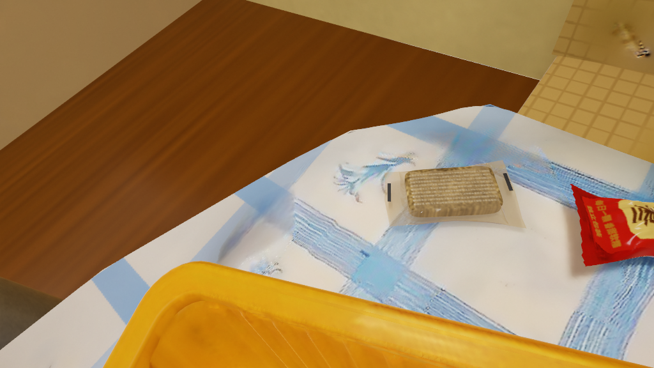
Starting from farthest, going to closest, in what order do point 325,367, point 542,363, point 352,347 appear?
point 325,367
point 352,347
point 542,363

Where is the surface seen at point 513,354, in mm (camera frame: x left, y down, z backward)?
(-52, 48, -99)

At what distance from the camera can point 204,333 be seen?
145 millimetres

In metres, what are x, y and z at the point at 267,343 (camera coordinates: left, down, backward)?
(0.023, 0.063, -0.140)

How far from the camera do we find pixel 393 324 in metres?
0.112

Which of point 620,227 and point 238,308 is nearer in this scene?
point 238,308

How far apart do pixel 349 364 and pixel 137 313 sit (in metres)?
0.083

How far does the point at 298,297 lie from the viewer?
0.409 feet

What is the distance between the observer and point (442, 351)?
0.342 feet

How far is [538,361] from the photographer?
97 mm

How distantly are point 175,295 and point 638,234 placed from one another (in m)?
0.224

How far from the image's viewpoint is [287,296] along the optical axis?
0.414 feet

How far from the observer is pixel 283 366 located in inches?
6.08

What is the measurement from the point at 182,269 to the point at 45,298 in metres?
0.367

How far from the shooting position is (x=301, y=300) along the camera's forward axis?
0.407 feet

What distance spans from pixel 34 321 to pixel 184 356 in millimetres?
325

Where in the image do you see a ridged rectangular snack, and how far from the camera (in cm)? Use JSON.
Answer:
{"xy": [437, 190], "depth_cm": 23.5}

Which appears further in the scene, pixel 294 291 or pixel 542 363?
pixel 294 291
